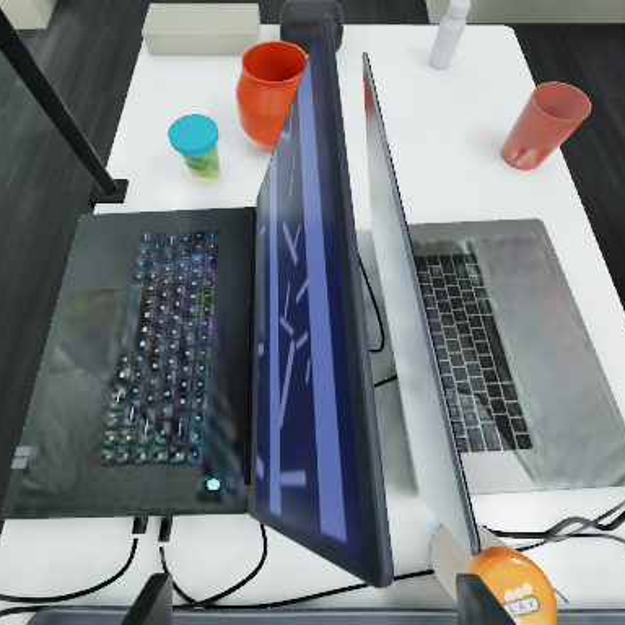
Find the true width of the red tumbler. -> 77 mm
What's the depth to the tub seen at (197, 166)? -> 524 mm
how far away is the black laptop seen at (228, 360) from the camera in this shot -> 421 mm
